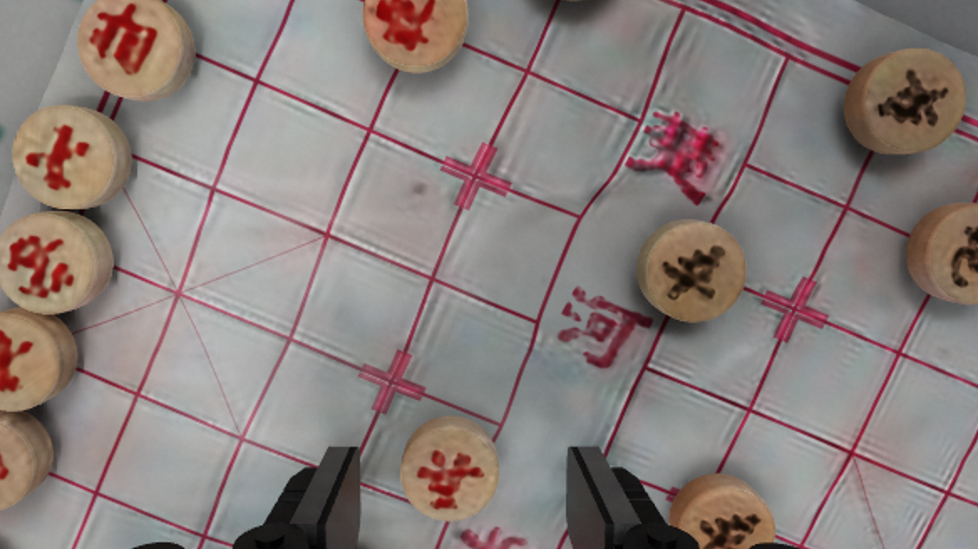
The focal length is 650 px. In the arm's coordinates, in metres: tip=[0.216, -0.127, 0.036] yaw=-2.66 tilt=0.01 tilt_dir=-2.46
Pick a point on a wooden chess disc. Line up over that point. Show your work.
Wooden chess disc: pixel (885, 89)
Where the gripper would land: (463, 474)
Gap right in the picture ≈ 0.100 m
Gap up in the picture ≈ 0.093 m
Picture right, in the arm's axes = (cos(yaw), sin(yaw)) = (cos(-2.66), sin(-2.66)) = (-0.886, -0.463)
Picture up, in the arm's axes = (-sin(yaw), cos(yaw)) = (0.463, -0.886)
Move = gap right * picture right + gap up * picture up = 0.100 * (-0.886, -0.463) + 0.093 * (0.463, -0.886) = (-0.046, -0.129) m
New position = tip + move = (0.216, -0.127) + (-0.046, -0.129) = (0.170, -0.256) m
Distance to move = sqrt((-0.046)^2 + (-0.129)^2) = 0.137 m
Lined up already (within 0.02 m)? 0.137 >= 0.02, so no
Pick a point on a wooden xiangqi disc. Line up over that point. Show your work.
Wooden xiangqi disc: pixel (0, 359)
Where the gripper would land: (463, 474)
Gap right in the picture ≈ -0.112 m
Gap up in the picture ≈ 0.030 m
Picture right, in the arm's axes = (cos(yaw), sin(yaw)) = (cos(-2.66), sin(-2.66)) = (-0.886, -0.463)
Picture up, in the arm's axes = (-sin(yaw), cos(yaw)) = (0.463, -0.886)
Move = gap right * picture right + gap up * picture up = -0.112 * (-0.886, -0.463) + 0.030 * (0.463, -0.886) = (0.113, 0.025) m
New position = tip + move = (0.216, -0.127) + (0.113, 0.025) = (0.329, -0.102) m
Distance to move = sqrt(0.113^2 + 0.025^2) = 0.116 m
Lined up already (within 0.02 m)? 0.116 >= 0.02, so no
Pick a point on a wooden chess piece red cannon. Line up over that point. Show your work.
Wooden chess piece red cannon: pixel (406, 19)
Where the gripper would land: (463, 474)
Gap right in the picture ≈ -0.012 m
Gap up in the picture ≈ 0.110 m
Picture right, in the arm's axes = (cos(yaw), sin(yaw)) = (cos(-2.66), sin(-2.66)) = (-0.886, -0.463)
Picture up, in the arm's axes = (-sin(yaw), cos(yaw)) = (0.463, -0.886)
Move = gap right * picture right + gap up * picture up = -0.012 * (-0.886, -0.463) + 0.110 * (0.463, -0.886) = (0.062, -0.092) m
New position = tip + move = (0.216, -0.127) + (0.062, -0.092) = (0.278, -0.219) m
Distance to move = sqrt(0.062^2 + (-0.092)^2) = 0.111 m
Lined up already (within 0.02 m)? 0.111 >= 0.02, so no
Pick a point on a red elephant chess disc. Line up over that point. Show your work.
Red elephant chess disc: pixel (126, 56)
Where the gripper would land: (463, 474)
Gap right in the picture ≈ -0.078 m
Gap up in the picture ≈ 0.102 m
Picture right, in the arm's axes = (cos(yaw), sin(yaw)) = (cos(-2.66), sin(-2.66)) = (-0.886, -0.463)
Picture up, in the arm's axes = (-sin(yaw), cos(yaw)) = (0.463, -0.886)
Move = gap right * picture right + gap up * picture up = -0.078 * (-0.886, -0.463) + 0.102 * (0.463, -0.886) = (0.116, -0.054) m
New position = tip + move = (0.216, -0.127) + (0.116, -0.054) = (0.332, -0.181) m
Distance to move = sqrt(0.116^2 + (-0.054)^2) = 0.128 m
Lined up already (within 0.02 m)? 0.128 >= 0.02, so no
